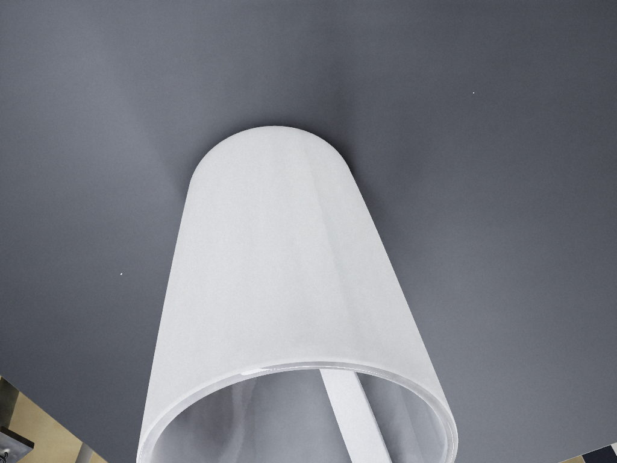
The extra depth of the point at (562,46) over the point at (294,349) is 9.7 cm.
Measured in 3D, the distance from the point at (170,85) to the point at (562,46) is 14.7 cm.
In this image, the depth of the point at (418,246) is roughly 30.2 cm.
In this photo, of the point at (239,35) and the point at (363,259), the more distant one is the point at (239,35).
